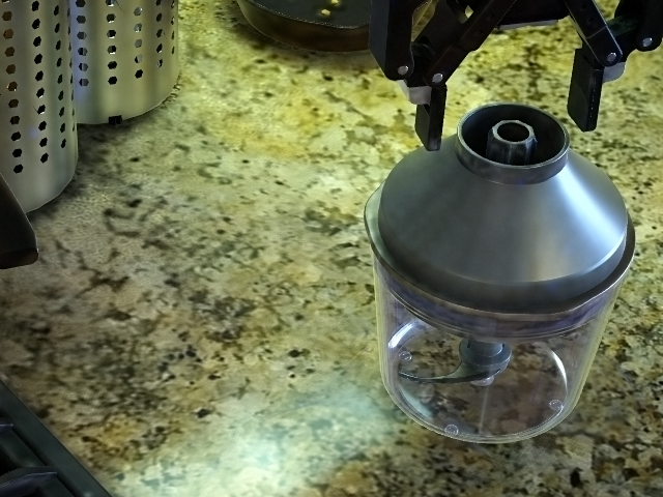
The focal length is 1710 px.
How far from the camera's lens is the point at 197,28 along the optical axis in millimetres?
1231

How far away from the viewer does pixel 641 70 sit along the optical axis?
3.989ft

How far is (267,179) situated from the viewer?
1089 mm

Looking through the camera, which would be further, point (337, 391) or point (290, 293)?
point (290, 293)

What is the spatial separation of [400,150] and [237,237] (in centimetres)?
14.3

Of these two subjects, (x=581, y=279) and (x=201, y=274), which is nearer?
(x=581, y=279)

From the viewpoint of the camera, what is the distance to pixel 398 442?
0.91 meters

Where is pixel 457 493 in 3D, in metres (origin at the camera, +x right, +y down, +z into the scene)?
(0.065, 0.126, 0.881)

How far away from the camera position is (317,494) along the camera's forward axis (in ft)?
2.87

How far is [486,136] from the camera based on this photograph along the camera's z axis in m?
0.87

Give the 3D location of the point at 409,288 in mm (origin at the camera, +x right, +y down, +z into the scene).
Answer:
(38, 20, 841)

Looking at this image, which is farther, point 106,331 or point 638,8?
point 106,331

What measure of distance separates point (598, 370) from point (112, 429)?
273mm

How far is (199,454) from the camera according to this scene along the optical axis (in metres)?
0.89

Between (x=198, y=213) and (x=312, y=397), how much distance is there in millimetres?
177

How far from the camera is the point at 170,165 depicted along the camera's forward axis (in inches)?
43.17

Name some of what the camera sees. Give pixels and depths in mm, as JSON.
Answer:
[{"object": "clear container", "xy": [455, 375], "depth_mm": 866}, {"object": "grey lid", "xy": [511, 247], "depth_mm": 825}]

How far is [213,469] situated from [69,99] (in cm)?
27.3
